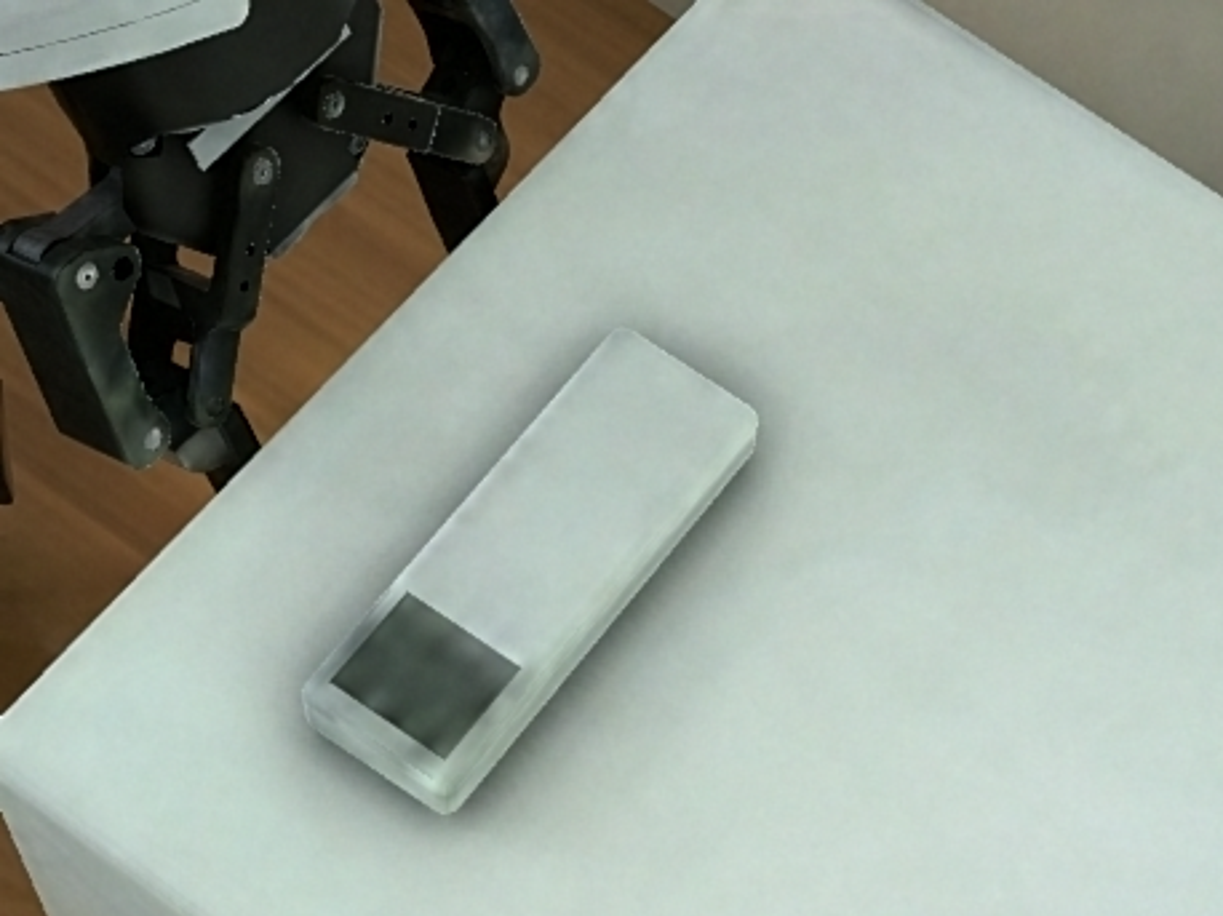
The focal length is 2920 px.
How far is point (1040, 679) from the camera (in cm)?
67.8
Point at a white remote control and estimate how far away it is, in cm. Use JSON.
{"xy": [668, 455], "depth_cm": 67.1}
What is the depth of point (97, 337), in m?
0.655
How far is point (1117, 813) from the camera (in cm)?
66.7
